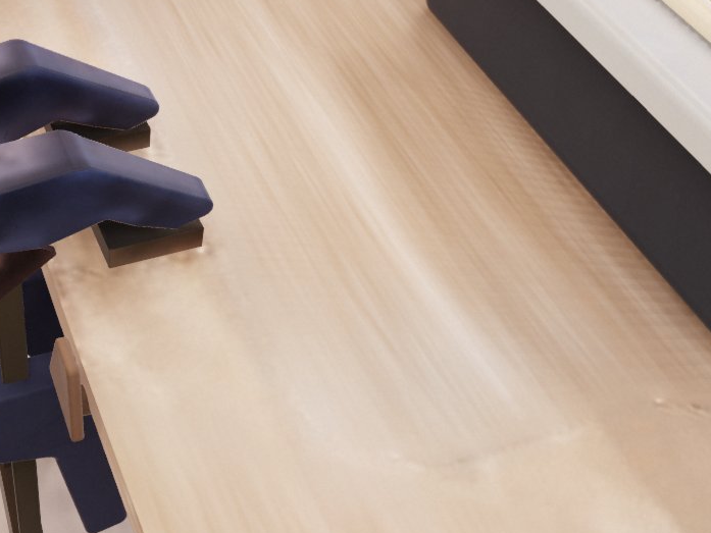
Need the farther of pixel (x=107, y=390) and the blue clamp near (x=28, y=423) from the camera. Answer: the blue clamp near (x=28, y=423)
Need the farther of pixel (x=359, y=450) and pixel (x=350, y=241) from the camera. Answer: pixel (x=350, y=241)
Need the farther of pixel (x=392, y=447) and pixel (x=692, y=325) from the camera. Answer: pixel (x=692, y=325)
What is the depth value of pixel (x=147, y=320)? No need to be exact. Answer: 0.31 metres
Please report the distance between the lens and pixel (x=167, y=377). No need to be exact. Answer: 0.30 metres
